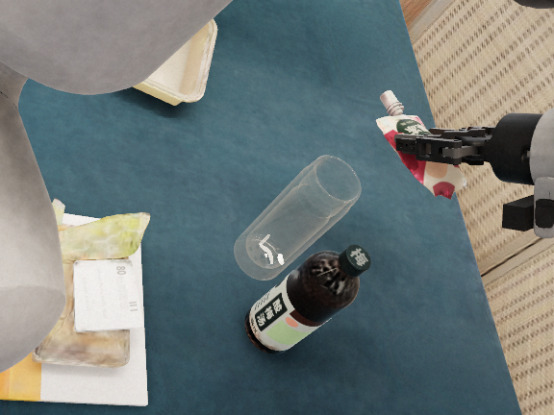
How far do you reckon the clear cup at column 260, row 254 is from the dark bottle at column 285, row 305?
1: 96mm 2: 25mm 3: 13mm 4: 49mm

1

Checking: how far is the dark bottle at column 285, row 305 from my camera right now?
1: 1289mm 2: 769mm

2

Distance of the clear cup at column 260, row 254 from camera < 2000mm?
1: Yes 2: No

1

